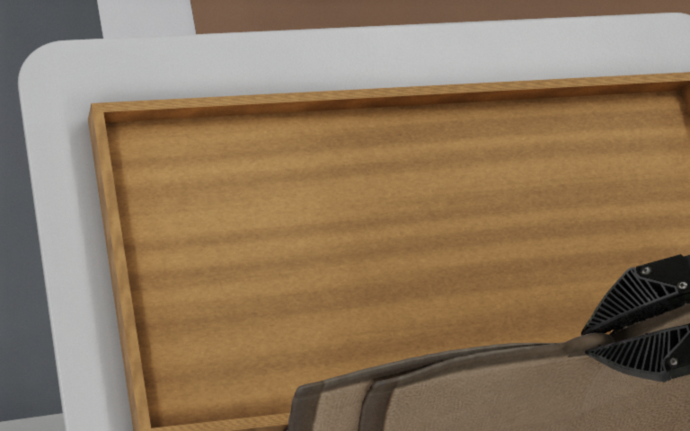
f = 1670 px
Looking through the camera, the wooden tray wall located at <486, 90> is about 4ft away.
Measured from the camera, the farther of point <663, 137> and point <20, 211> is point <20, 211>.
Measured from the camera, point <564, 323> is 4ft away.
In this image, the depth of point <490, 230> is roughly 4ft.
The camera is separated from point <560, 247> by 4ft.
